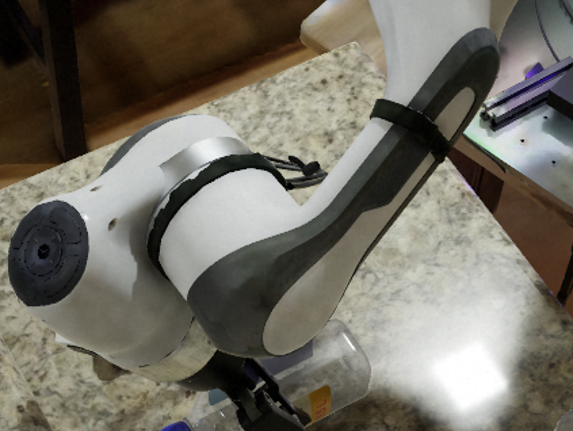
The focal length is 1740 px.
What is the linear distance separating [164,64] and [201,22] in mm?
106

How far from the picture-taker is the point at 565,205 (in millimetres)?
1749

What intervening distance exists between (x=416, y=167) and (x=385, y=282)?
0.452 metres

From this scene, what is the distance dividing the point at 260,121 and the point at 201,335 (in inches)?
18.31

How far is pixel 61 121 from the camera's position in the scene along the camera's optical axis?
259.3 cm

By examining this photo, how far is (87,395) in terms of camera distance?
146.9 centimetres

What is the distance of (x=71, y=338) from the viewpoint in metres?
1.147

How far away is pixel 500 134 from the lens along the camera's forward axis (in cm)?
179.2

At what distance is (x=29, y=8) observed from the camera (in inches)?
112.21

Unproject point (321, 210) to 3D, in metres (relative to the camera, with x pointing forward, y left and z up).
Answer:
(1.090, -0.022, 0.003)

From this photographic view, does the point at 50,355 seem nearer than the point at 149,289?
No

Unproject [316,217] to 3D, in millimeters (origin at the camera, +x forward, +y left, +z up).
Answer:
(1088, -19, -1)

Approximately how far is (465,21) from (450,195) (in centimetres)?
52.4

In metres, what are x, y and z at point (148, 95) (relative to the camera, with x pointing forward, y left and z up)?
(2.755, 0.218, 0.189)

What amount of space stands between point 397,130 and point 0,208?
0.593 m

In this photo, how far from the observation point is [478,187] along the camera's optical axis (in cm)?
192.2

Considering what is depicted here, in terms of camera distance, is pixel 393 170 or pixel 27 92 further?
pixel 27 92

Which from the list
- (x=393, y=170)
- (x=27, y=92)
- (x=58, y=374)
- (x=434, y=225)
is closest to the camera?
(x=393, y=170)

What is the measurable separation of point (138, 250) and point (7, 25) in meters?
1.670

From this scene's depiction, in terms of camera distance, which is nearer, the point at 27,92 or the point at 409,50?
the point at 409,50

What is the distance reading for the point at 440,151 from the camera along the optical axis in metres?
1.107

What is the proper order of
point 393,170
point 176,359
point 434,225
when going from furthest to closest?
point 434,225, point 176,359, point 393,170

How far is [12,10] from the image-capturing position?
2.648 metres
